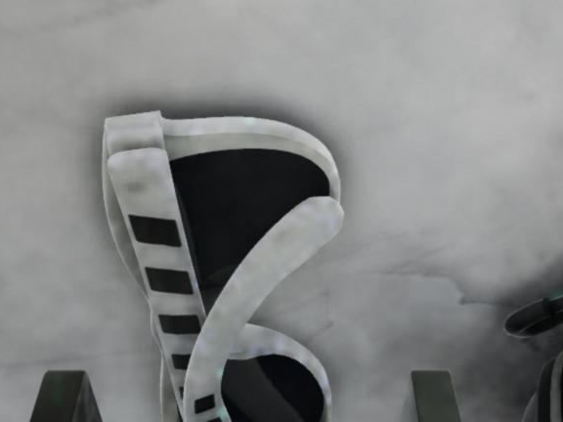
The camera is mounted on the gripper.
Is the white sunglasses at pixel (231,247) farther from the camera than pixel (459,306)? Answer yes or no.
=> No.
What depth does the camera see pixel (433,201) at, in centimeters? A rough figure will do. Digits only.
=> 14
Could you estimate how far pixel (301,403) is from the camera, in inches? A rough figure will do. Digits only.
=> 7
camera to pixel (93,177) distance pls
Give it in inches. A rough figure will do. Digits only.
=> 5
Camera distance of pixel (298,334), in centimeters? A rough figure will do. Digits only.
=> 16
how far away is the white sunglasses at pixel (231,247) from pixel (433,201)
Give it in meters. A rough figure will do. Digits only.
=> 0.04
